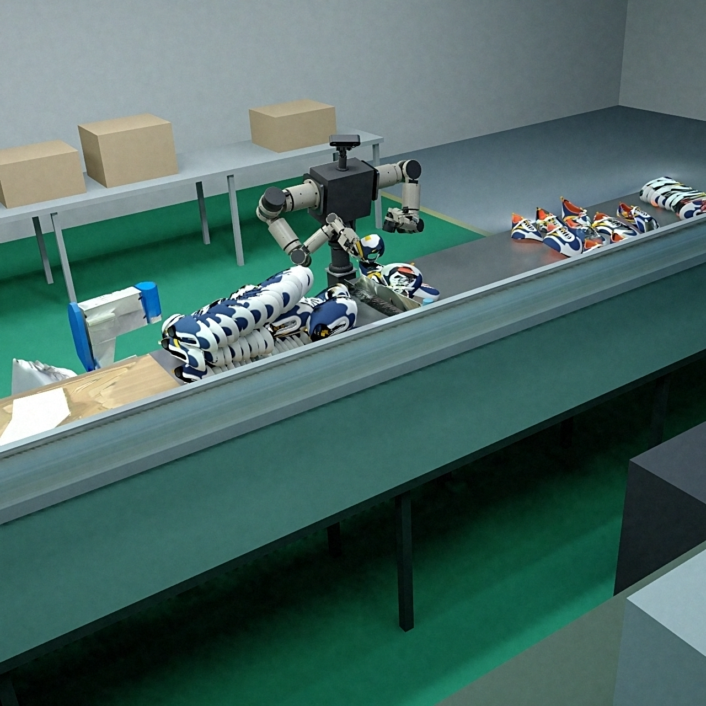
depth of the orange lined shoe seen at (x=559, y=235)
(Unit: m) No need to be exact. Reply in plain English. I'd estimate 4.5 m.
Compare the depth of the shoe uppers seen at (x=326, y=323) and the spot at (x=490, y=281); which is closer to the camera? Reply in plain English. The nearer one is the shoe uppers seen at (x=326, y=323).
Between the spot at (x=392, y=552) and the shoe uppers seen at (x=326, y=323), what's the distance, in m? No need to be exact. Reply in plain English. My estimate is 1.1 m.
Estimate the distance that separates the spot at (x=440, y=370) and the orange lined shoe seen at (x=559, y=235). (Unit: m) No need to be exact. Reply in plain English. Just about 1.4 m.
closest to cam between the spot at (x=663, y=485) and the spot at (x=392, y=552)? Reply in plain English. The closer one is the spot at (x=663, y=485).
